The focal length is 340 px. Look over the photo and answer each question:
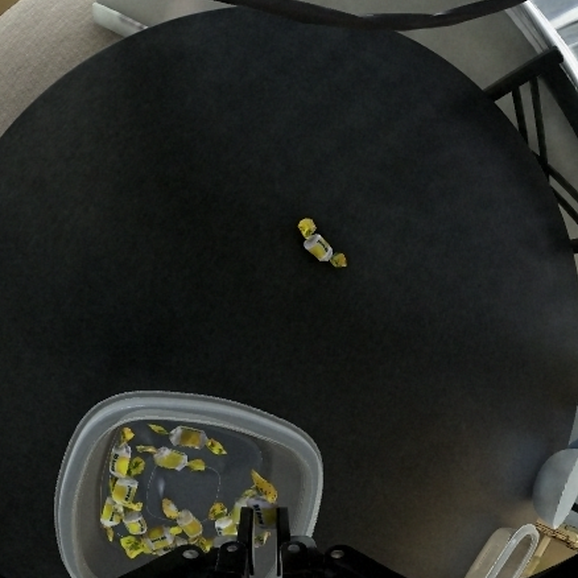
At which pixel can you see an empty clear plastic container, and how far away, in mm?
(494, 564), 335 mm

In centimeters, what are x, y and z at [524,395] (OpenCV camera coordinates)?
(36.9, 14.8, 41.3)

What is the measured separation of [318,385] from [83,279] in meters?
0.198

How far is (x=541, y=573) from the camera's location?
1.0 centimetres

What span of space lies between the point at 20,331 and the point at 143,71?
0.225 metres

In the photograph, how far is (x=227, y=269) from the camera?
243 millimetres

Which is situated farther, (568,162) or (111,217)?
(568,162)

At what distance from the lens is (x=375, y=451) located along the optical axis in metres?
0.287

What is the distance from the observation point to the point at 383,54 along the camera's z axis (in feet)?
1.099

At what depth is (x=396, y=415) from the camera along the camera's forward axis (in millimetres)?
299

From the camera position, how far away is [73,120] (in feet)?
0.657

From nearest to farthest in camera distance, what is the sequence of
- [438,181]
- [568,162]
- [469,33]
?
1. [438,181]
2. [469,33]
3. [568,162]

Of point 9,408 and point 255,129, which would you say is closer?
point 9,408

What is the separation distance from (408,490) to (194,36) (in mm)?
505

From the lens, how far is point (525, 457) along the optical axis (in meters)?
0.425

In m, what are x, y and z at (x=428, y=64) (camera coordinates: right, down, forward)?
(0.194, -0.318, 0.371)

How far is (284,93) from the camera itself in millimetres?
274

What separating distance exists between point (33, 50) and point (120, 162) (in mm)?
1252

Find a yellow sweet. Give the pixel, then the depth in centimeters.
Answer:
(263, 507), 15.0 centimeters

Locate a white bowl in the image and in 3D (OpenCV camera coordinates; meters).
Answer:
(568,467), at (0.501, 0.285, 0.385)
